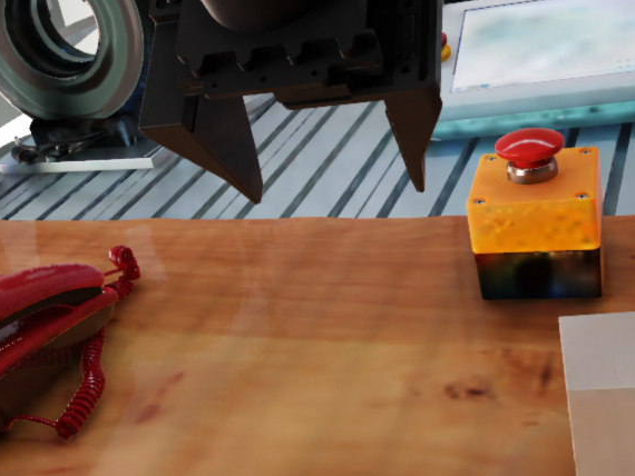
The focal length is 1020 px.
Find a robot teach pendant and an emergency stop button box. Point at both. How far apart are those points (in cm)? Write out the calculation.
Robot teach pendant: pixel (598, 75), depth ≈ 81.6 cm
Emergency stop button box: pixel (528, 244), depth ≈ 59.0 cm
Offset in the image plane ≈ 17.0 cm
Depth offset = 81.6 - 59.0 = 22.6 cm
Straight-line distance = sqrt(offset in the image plane^2 + depth offset^2) = sqrt(17.0^2 + 22.6^2) = 28.3 cm
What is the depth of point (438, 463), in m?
0.491
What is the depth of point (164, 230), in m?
0.818
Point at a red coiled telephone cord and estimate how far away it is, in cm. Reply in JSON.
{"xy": [90, 367], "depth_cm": 63.3}
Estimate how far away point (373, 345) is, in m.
0.598
